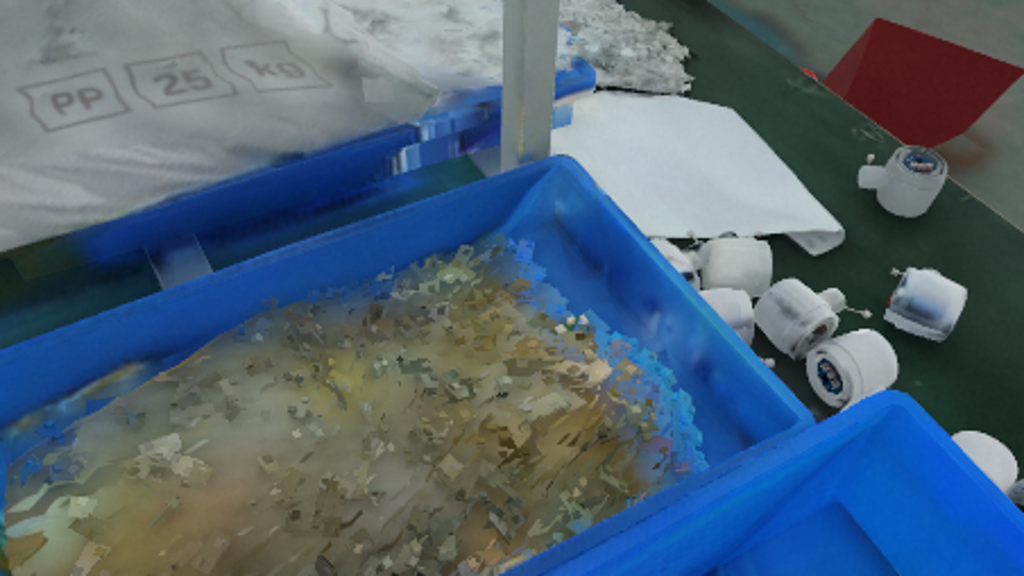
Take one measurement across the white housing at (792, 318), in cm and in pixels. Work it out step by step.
Actual size ≈ 8.3 cm
Edge pixels: (765, 335), (838, 290)
Apparent size = √((838 − 765)² + (335 − 290)²) = 86 px
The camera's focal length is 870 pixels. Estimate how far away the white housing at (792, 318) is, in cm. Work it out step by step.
Distance from the camera = focal length × actual size ÷ apparent size = 870 × 8.3 ÷ 86 = 84.0 cm
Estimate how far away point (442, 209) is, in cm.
82.5
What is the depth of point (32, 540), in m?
0.63
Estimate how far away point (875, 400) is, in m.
0.62
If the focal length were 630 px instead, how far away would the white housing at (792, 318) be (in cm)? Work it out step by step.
Distance from the camera = focal length × actual size ÷ apparent size = 630 × 8.3 ÷ 86 = 60.8 cm
